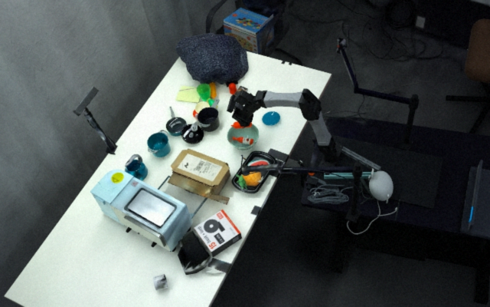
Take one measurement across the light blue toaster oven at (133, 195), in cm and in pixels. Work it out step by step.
Real span ≈ 48.8 cm
Endpoints: (102, 177), (190, 229)
Apparent span = √((190 − 102)² + (229 − 177)²) = 102 px
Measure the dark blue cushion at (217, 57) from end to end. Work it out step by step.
Real span ≈ 36.5 cm
Endpoints: (186, 63), (246, 53)
Apparent span = √((246 − 186)² + (63 − 53)²) = 61 px
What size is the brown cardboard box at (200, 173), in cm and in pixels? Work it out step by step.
Real span ≈ 28.6 cm
Endpoints: (172, 163), (225, 183)
Apparent span = √((225 − 172)² + (183 − 163)²) = 57 px
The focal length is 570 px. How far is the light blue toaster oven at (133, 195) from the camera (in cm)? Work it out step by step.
Distance = focal length × real span ÷ apparent span = 570 × 48.8 ÷ 102 = 272.7 cm
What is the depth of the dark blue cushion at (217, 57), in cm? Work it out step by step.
Distance = focal length × real span ÷ apparent span = 570 × 36.5 ÷ 61 = 341.1 cm
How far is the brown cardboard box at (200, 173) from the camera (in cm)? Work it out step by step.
Distance = focal length × real span ÷ apparent span = 570 × 28.6 ÷ 57 = 286.0 cm
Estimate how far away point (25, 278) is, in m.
2.710
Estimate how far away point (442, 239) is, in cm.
336.4
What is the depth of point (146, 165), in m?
3.018
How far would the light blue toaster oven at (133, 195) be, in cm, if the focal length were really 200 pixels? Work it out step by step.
Distance = focal length × real span ÷ apparent span = 200 × 48.8 ÷ 102 = 95.7 cm
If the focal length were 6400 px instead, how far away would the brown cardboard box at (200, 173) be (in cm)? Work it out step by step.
Distance = focal length × real span ÷ apparent span = 6400 × 28.6 ÷ 57 = 3211.2 cm
